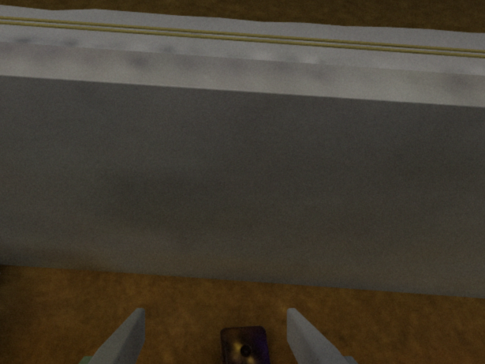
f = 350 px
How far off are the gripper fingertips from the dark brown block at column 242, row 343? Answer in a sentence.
From the fingertips, the distance to the dark brown block at column 242, row 343 comes to 0.096 m.

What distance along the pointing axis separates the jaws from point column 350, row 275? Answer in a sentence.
Along the tool axis, point column 350, row 275 sits beyond the tool tip by 0.113 m.

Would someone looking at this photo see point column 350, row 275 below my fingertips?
No.

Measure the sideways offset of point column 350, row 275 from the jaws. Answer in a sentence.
Lining my fingers up with point column 350, row 275 takes a sideways move of 0.120 m right.

